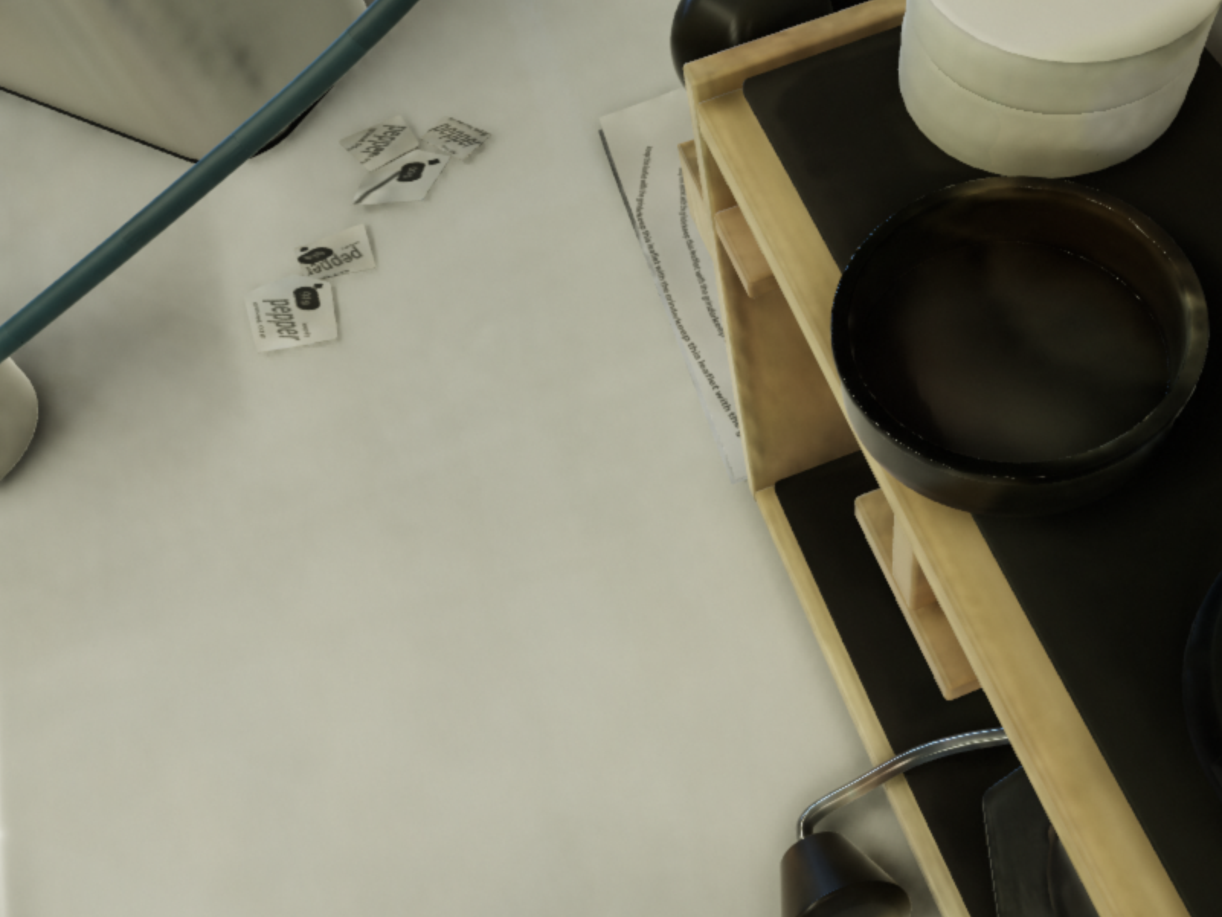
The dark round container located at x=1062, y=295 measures 6.9 cm across.
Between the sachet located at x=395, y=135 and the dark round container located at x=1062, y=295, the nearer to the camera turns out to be the dark round container.
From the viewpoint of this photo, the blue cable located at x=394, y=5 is 35.3 cm away.
